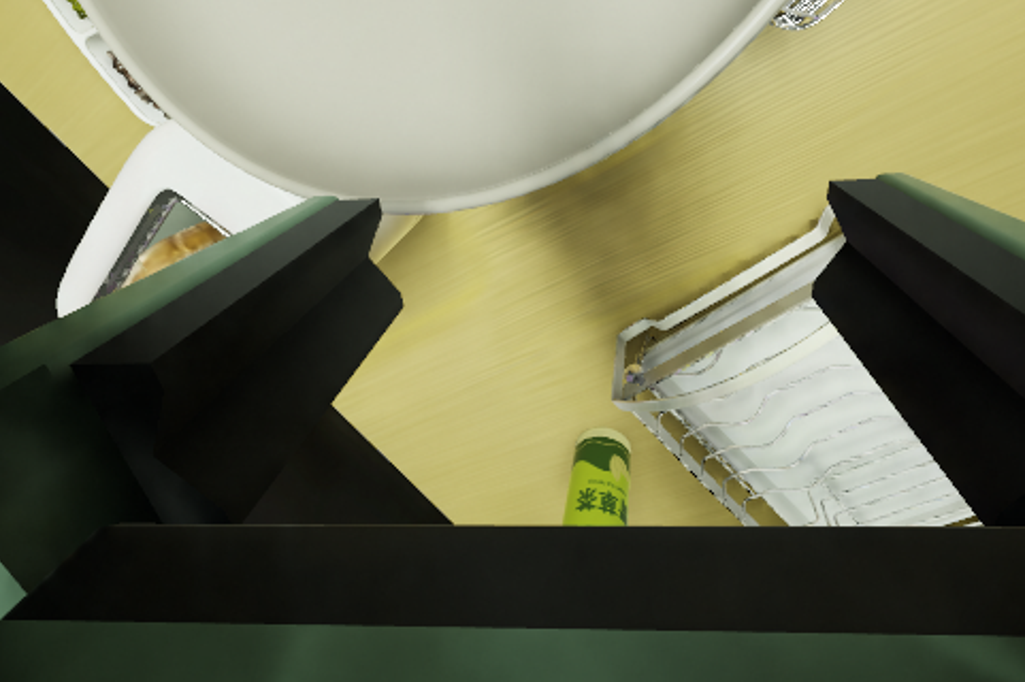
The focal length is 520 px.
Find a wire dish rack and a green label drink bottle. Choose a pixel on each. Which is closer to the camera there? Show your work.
Wire dish rack: pixel (827, 333), depth ≈ 32.2 cm
Green label drink bottle: pixel (589, 497), depth ≈ 48.9 cm
Compare the depths: 32.2 < 48.9
Closer to the camera: wire dish rack
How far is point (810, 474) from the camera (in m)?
0.553
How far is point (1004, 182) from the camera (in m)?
0.391
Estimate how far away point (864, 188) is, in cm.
7.9
